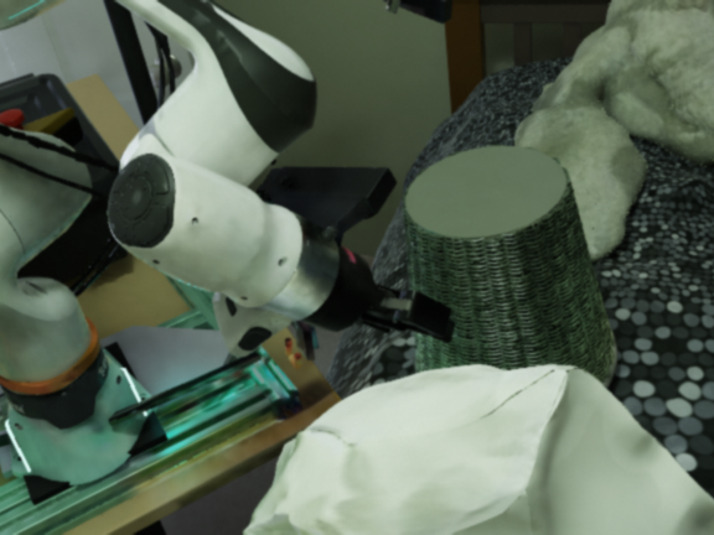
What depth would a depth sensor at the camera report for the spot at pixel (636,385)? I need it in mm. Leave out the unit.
1133
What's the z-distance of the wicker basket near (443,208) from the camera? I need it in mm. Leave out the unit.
1021
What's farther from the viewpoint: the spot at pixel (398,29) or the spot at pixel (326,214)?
spot at pixel (398,29)
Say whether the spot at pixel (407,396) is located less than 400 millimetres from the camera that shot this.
Nope.
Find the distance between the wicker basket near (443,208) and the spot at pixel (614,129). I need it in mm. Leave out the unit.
557
